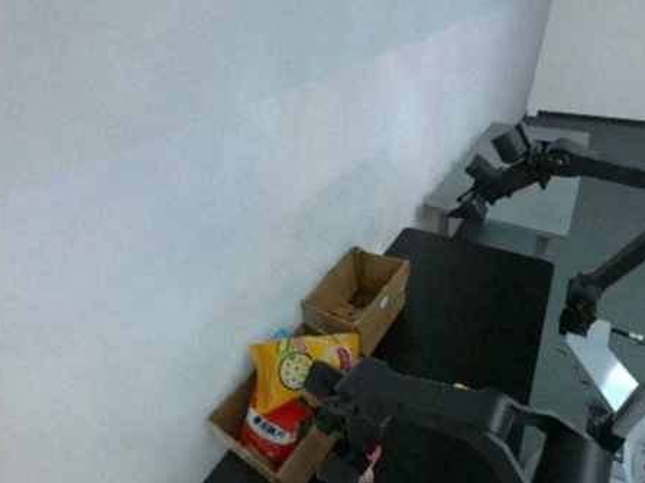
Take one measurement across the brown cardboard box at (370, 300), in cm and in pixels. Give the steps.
True span ≈ 25.0 cm
Edge pixels: (328, 272), (396, 317)
Apparent span = √((396 − 328)² + (317 − 272)²) = 82 px
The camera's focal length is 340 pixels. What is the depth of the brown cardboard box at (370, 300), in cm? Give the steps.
Distance from the camera = focal length × true span / apparent span = 340 × 25.0 / 82 = 103.7 cm
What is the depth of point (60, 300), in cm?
41.3
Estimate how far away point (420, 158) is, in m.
1.41
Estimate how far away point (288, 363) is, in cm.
68.2
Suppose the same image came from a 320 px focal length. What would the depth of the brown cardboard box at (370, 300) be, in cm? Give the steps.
Distance from the camera = focal length × true span / apparent span = 320 × 25.0 / 82 = 97.6 cm
